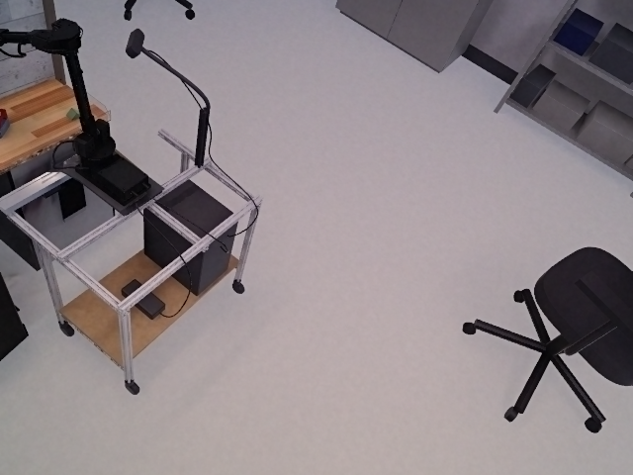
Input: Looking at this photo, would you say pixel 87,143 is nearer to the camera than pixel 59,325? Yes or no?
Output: yes
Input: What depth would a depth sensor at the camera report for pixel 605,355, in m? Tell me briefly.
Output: In this image, the depth of pixel 605,355 is roughly 1.56 meters.
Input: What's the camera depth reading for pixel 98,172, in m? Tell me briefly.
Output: From where the picture was taken, pixel 98,172 is about 1.29 meters away.
